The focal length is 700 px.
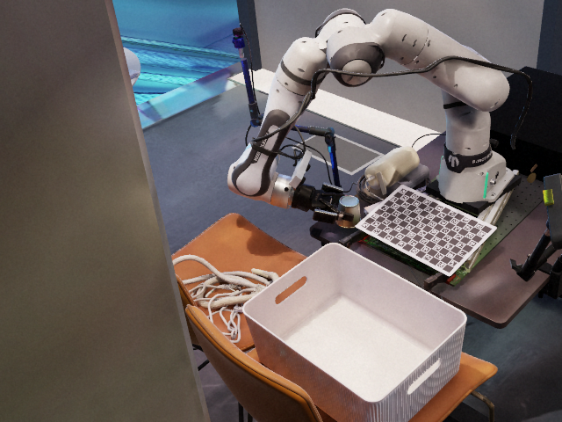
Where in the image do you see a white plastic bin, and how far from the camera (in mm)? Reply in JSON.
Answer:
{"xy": [324, 328], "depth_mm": 1630}

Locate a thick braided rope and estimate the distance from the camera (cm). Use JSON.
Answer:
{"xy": [176, 260], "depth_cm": 180.0}

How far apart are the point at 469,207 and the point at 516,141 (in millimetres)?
302

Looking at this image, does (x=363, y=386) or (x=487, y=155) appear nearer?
(x=363, y=386)

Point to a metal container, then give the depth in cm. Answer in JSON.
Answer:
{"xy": [349, 201], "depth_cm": 188.1}

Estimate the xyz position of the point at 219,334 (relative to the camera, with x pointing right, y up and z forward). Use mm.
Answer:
(-114, -227, 1293)

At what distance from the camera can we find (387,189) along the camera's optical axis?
79.17 inches

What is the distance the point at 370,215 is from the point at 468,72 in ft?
1.495

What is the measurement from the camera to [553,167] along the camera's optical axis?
1957mm

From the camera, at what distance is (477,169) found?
5.978 ft

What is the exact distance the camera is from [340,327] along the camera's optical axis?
5.335 ft

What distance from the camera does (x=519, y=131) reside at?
80.21 inches

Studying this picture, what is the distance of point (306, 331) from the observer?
1629 mm

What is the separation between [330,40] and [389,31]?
0.440ft

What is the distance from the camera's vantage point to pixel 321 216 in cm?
184.7

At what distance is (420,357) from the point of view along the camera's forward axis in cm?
152.4

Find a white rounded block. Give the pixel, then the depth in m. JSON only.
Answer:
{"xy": [396, 168], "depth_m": 1.996}

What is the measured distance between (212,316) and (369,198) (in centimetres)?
57.7

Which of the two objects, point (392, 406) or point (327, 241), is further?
point (327, 241)

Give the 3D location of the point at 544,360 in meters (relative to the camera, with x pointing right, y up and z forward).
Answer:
(0.914, -0.515, 2.432)

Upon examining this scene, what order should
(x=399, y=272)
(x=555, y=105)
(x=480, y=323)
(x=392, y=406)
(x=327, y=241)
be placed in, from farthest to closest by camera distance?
(x=480, y=323) > (x=555, y=105) > (x=327, y=241) > (x=399, y=272) > (x=392, y=406)
